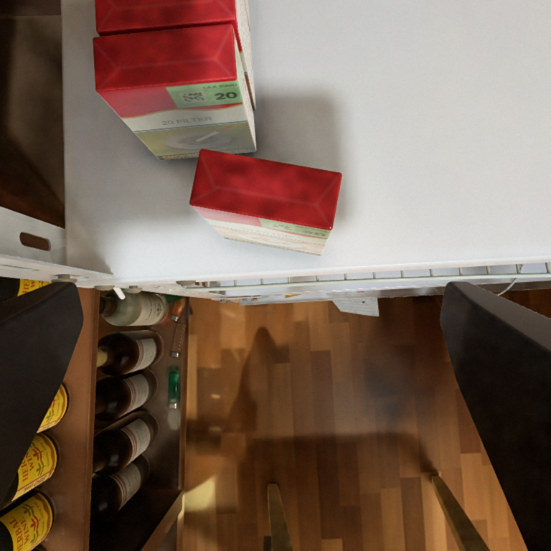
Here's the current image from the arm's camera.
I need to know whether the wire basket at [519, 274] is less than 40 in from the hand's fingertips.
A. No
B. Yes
B.
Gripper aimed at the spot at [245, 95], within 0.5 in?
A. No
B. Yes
A.
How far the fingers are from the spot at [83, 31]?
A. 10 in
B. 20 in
A.
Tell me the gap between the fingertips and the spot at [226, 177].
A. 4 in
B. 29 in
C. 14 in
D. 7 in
A.
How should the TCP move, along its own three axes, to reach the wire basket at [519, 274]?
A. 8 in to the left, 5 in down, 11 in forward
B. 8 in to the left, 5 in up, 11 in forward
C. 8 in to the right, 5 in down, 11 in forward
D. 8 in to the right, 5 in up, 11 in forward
C.
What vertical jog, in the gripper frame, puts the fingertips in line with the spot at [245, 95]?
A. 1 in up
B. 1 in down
A.
